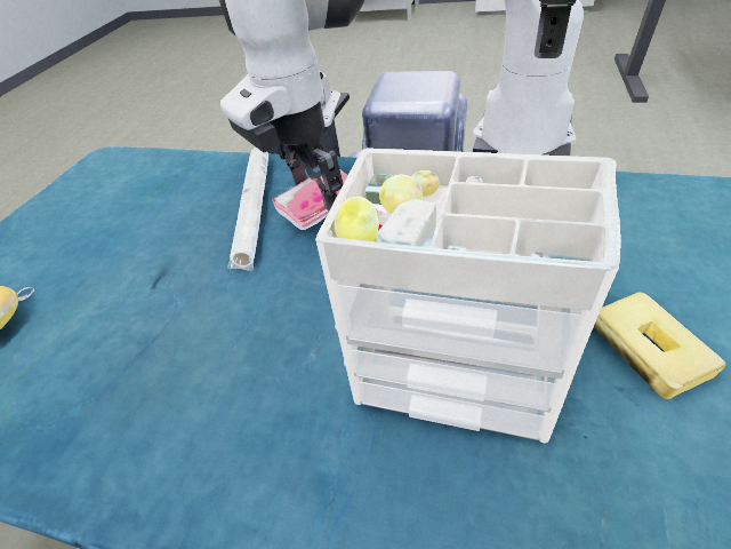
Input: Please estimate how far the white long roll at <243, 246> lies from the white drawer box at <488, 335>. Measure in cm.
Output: ~43.4cm
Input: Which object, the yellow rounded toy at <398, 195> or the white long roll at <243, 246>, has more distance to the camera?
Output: the white long roll
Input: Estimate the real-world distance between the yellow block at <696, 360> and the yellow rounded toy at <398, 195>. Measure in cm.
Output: ~37.7cm
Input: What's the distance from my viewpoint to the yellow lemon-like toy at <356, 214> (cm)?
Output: ~29.4cm
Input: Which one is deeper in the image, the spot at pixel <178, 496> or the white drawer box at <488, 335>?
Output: the spot at pixel <178, 496>
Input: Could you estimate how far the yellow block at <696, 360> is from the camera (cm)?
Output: ~43.7cm
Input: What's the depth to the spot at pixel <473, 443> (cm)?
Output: ~42.9cm
